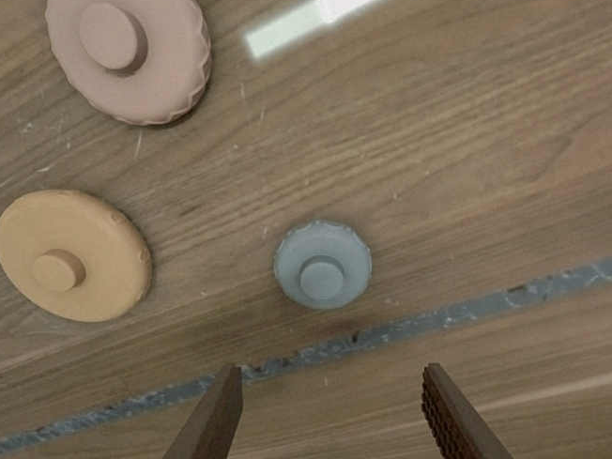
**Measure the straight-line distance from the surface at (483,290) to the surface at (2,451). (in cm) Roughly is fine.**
approximately 46 centimetres

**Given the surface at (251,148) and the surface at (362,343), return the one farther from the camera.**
the surface at (362,343)

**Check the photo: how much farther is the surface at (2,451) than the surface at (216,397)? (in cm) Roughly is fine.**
approximately 21 centimetres

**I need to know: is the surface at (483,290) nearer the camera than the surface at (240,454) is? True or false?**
true

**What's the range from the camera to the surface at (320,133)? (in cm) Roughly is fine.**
approximately 17 centimetres

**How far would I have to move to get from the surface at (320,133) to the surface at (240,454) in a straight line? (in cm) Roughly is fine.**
approximately 29 centimetres

